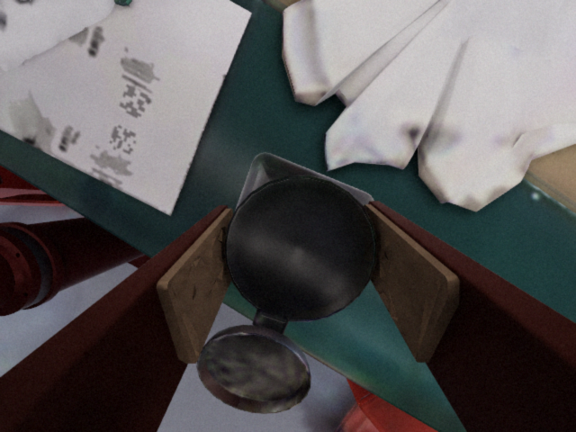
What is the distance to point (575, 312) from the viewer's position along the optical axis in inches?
7.36

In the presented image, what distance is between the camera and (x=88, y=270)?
0.360 metres

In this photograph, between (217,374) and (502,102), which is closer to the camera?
(217,374)

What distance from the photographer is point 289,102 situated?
0.557 ft

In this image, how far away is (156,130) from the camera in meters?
0.175

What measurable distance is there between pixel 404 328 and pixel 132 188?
0.232 m

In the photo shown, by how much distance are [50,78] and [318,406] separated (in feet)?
5.386

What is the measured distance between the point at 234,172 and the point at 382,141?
5.27 inches

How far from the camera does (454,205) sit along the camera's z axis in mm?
177

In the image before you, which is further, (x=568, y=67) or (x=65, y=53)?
(x=65, y=53)

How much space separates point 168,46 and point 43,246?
36.3 centimetres

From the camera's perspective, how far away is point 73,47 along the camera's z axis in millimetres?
168

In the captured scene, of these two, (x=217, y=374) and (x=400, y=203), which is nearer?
(x=217, y=374)

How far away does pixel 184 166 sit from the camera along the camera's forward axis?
0.585 feet

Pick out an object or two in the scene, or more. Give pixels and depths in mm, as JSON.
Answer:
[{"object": "stained white paper", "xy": [108, 84], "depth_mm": 171}]

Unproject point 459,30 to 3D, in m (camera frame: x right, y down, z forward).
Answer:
(0.116, -0.126, 0.127)

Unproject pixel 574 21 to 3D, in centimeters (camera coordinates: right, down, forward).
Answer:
(19.5, -13.2, 12.7)

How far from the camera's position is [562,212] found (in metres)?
0.175
